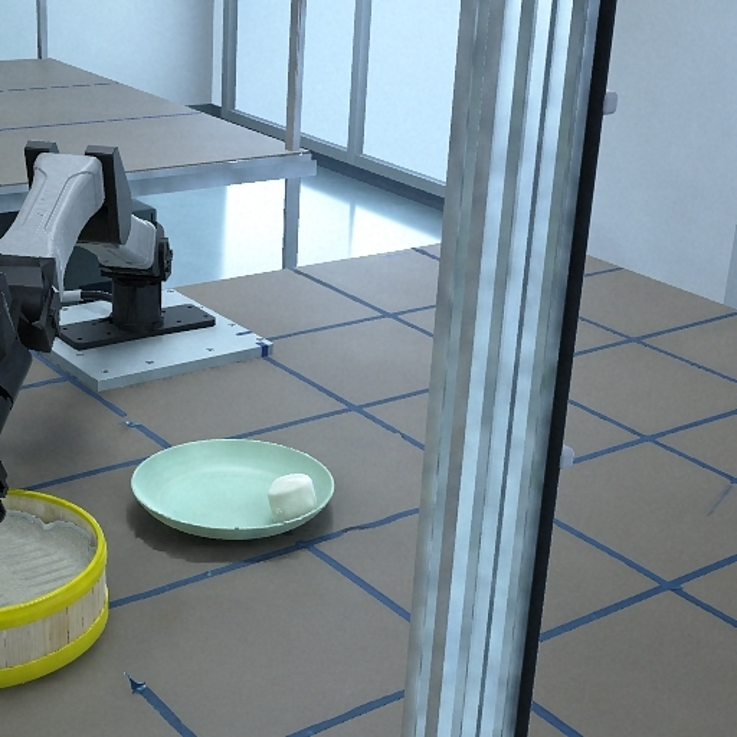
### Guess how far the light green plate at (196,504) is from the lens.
1.39 m

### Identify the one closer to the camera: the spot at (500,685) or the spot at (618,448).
the spot at (500,685)

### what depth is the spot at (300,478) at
1.36 m

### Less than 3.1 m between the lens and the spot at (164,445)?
yes

